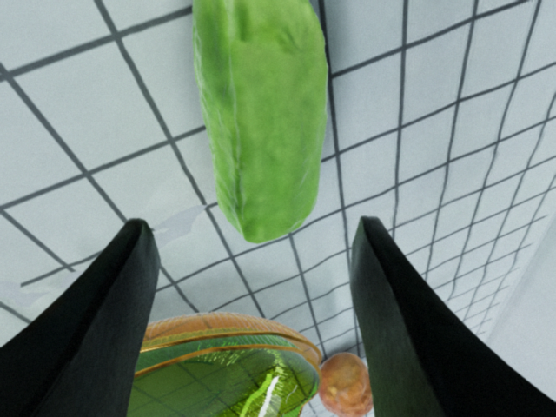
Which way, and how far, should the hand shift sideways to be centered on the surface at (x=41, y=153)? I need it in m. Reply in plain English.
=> The side-to-side move that centers the gripper on the surface at (x=41, y=153) is 0.089 m left.
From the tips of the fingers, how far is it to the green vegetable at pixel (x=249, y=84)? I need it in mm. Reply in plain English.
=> The gap between the jaw tips and the green vegetable at pixel (x=249, y=84) is about 48 mm.
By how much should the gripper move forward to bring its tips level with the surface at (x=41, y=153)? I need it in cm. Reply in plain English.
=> Only counting the approach direction, the surface at (x=41, y=153) is forward of the fingertip plane by 4.2 cm.
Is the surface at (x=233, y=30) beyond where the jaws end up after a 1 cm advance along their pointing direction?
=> Yes.
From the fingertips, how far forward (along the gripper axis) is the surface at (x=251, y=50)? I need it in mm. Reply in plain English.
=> Only counting the approach direction, the surface at (x=251, y=50) is forward of the fingertip plane by 32 mm.
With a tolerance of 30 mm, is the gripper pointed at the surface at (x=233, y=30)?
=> No.
